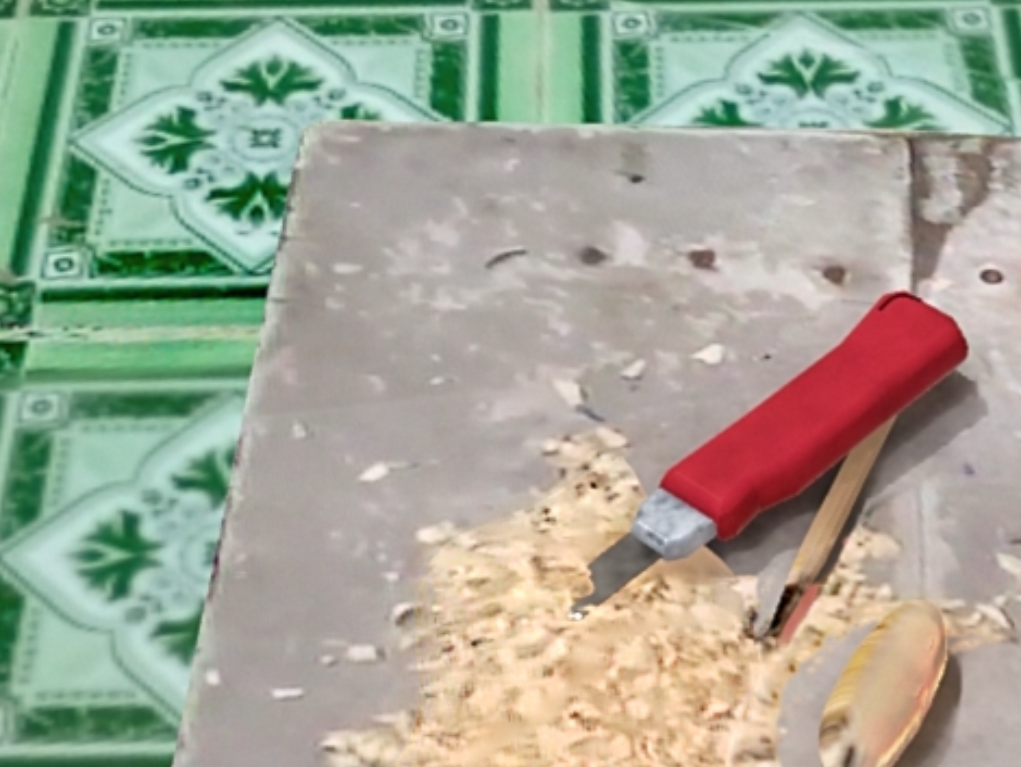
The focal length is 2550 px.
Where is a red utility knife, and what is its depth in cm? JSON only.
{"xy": [843, 403], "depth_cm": 92.2}
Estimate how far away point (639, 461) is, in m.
0.939
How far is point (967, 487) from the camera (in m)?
0.929
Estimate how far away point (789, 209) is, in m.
1.030
